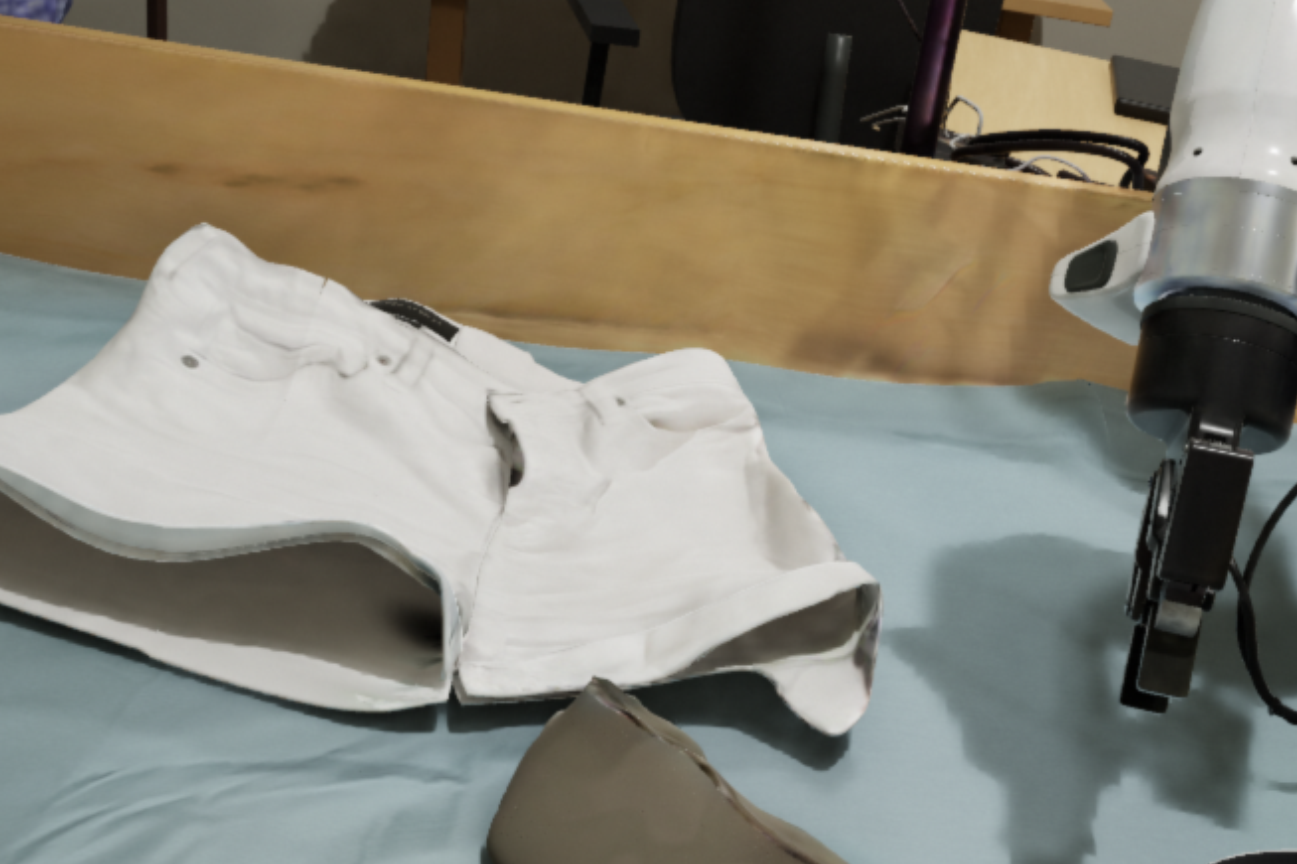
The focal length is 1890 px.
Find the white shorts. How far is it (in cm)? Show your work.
Position in the image: (233, 414)
Edges: (26, 406), (881, 621)
Span in the image = √((881 - 26)² + (621 - 406)²) = 882 px
Actual span ≈ 46.9 cm
Depth = focal length × actual span / span in the image = 1890 × 46.9 / 882 = 100.5 cm
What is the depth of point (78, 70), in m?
1.16
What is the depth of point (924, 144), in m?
1.81
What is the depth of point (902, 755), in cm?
94.1
